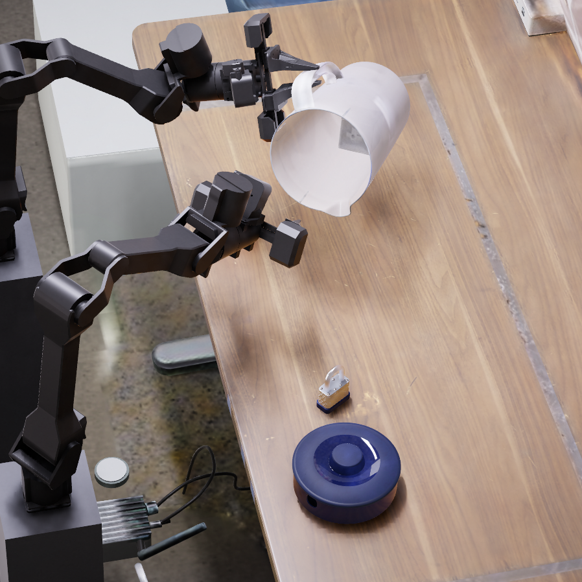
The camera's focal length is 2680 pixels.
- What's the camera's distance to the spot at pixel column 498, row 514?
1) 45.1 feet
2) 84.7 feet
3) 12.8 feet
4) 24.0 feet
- 3) 12.8 feet
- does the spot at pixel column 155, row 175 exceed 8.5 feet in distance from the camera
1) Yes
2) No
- 1) Yes
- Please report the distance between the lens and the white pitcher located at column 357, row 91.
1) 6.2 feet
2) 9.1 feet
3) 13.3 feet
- 3) 13.3 feet
